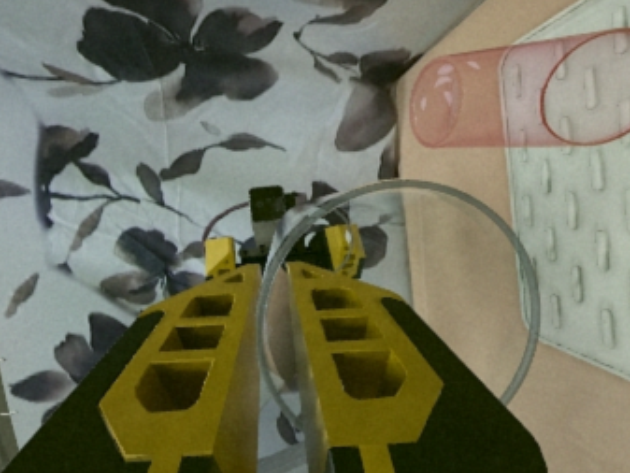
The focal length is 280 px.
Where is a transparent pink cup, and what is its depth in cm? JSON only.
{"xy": [462, 96], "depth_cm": 18.2}
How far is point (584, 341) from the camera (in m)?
0.258
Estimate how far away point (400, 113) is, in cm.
51.7
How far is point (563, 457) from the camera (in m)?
0.292
